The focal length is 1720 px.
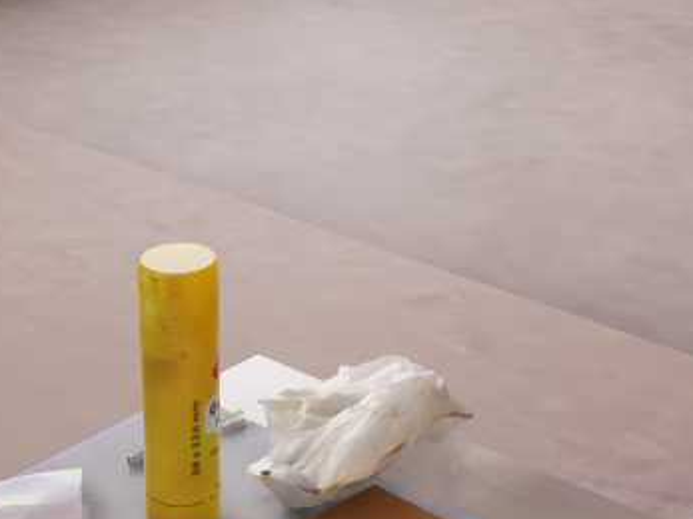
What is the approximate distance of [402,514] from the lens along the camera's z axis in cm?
67.9

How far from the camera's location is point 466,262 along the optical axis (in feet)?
6.851

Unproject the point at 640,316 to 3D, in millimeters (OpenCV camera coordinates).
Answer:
(334, 65, 1958)

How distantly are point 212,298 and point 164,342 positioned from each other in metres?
0.024

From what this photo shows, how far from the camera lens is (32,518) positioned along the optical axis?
26.17 inches

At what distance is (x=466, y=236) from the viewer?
2.162m

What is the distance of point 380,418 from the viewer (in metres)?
0.686

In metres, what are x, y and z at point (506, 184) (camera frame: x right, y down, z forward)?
(0.216, -0.101, 2.329)

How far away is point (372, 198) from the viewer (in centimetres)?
227.4

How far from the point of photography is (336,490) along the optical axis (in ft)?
2.216

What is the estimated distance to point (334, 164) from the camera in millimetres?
2387

